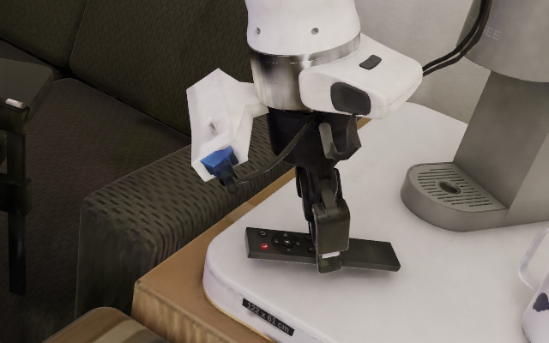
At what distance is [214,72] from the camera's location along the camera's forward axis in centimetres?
52.9

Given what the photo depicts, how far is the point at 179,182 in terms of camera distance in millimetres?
773

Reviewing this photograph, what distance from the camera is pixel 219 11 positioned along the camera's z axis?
1172 millimetres

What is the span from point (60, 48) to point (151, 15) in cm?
27.9

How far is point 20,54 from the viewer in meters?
1.426

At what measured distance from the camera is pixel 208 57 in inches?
46.54

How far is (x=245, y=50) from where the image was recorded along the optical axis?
115.4 centimetres

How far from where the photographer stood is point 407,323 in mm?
551

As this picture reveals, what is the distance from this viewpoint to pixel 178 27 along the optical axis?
1.205m

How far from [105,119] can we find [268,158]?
503 mm

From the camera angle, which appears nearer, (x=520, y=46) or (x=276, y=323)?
(x=276, y=323)

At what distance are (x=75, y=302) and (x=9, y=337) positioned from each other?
14.0cm

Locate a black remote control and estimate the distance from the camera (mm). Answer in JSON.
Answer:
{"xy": [267, 247], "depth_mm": 561}

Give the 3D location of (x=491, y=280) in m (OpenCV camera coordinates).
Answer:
(0.229, 0.115, 0.636)

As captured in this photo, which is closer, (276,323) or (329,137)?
(329,137)

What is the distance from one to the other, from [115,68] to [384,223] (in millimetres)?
810

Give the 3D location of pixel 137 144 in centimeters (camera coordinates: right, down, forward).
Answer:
(-26.7, -5.3, 117.8)
